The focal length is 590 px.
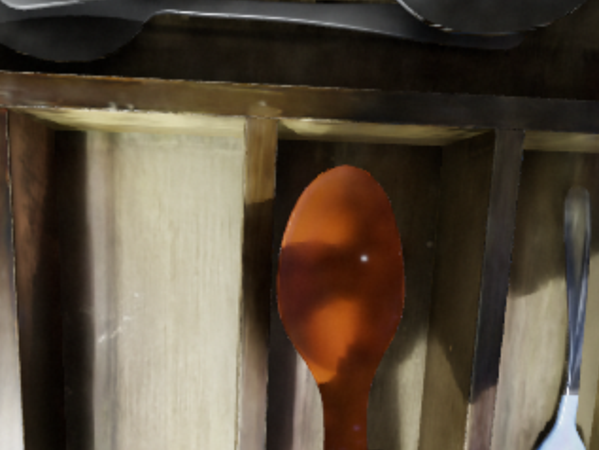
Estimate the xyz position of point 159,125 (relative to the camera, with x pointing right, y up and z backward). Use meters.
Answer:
(-0.043, 0.028, -0.186)

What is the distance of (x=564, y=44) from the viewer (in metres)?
0.22

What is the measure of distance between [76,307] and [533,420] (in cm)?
17.6

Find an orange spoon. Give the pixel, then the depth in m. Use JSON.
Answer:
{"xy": [324, 318], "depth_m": 0.155}

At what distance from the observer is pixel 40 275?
18.1cm

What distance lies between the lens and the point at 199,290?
0.21 m

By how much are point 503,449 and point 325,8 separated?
0.17 m

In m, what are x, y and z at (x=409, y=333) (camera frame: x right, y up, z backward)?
(0.040, -0.042, -0.216)

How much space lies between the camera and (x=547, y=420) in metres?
0.22

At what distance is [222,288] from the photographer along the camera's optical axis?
0.681ft

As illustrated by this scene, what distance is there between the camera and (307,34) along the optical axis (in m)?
0.21

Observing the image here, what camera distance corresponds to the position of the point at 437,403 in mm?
200

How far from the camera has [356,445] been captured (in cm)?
14.8
